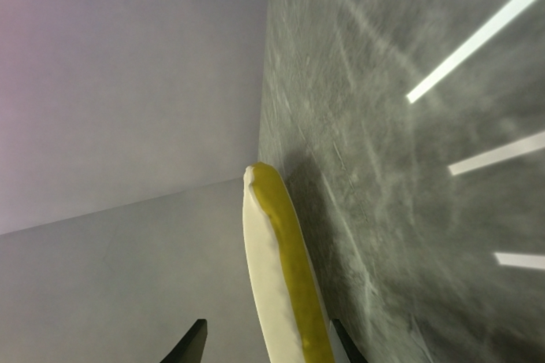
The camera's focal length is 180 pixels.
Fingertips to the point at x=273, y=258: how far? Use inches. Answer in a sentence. Right now, the point at x=273, y=258 is 2.7 inches from the gripper tips.
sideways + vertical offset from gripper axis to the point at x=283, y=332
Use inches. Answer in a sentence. To line the gripper up with the point at x=283, y=332 in its own frame, it should move 0.4 inches right and 2.3 inches down.
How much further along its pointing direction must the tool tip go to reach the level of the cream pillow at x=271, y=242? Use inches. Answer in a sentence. The forward offset of the cream pillow from the gripper's fingertips along the approach axis is 2.4 inches.
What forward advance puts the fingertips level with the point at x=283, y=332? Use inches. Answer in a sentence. The axial distance from the jaws to the point at x=283, y=332 is 2.7 inches.
